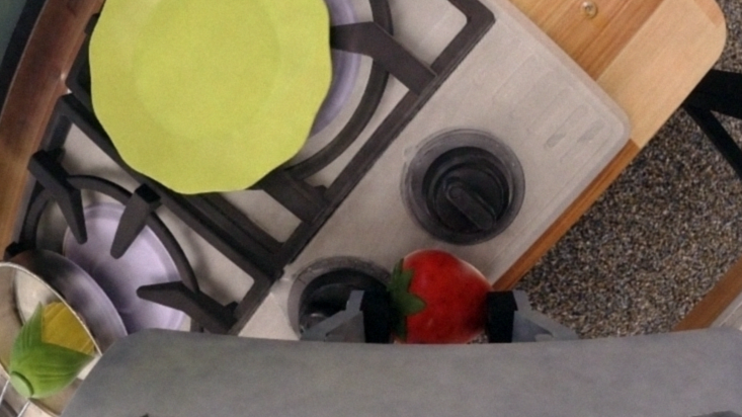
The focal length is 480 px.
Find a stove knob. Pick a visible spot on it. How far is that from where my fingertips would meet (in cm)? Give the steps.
Where the fingertips would meet: at (438, 305), depth ≈ 18.2 cm
Stove knob: at (468, 177), depth ≈ 18.0 cm
Ahead = object depth − fingertip depth = 18.0 − 18.2 = -0.2 cm
Right of the fingertips ≈ 1.1 cm
Down from the fingertips ≈ -4.9 cm
Straight-line distance = √(ahead² + right² + down²) = √((-0.2)² + 1.1² + (-4.9)²) = 5.0 cm
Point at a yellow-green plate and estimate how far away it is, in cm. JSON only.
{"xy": [229, 97], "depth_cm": 16.0}
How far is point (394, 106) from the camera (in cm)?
18.6
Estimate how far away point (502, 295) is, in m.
0.17
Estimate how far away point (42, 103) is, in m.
0.19
